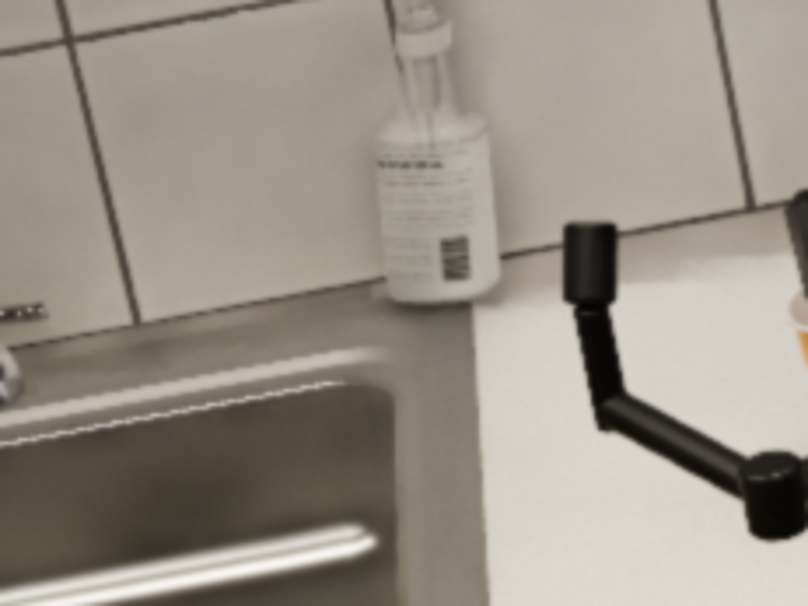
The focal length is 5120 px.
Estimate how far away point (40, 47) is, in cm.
324.2
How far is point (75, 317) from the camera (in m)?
3.314
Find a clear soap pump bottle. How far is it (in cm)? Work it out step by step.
Location: (431, 120)
Opposite edges: (377, 135), (489, 125)
Span in pixels = √((489 - 377)² + (135 - 125)²) = 112 px
True span ≈ 7.2 cm
Distance from the camera = focal length × true span / span in pixels = 5120 × 7.2 / 112 = 329.1 cm
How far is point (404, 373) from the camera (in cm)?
319.7
